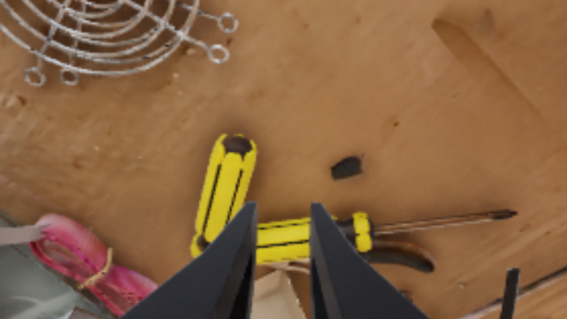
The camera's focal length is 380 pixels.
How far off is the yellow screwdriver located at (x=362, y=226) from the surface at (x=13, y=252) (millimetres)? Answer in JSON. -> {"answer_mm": 196}
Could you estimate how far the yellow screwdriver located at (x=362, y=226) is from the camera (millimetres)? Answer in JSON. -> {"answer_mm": 193}
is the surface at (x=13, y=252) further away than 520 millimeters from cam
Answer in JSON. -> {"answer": false}
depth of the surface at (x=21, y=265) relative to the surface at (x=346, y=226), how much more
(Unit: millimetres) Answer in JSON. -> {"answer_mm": 38}
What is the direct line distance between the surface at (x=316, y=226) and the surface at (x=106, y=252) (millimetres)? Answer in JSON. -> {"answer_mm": 171}
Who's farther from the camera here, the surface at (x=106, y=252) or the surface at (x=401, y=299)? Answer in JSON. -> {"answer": "surface at (x=106, y=252)"}
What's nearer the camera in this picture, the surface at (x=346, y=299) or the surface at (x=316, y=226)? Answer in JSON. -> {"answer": "surface at (x=346, y=299)"}
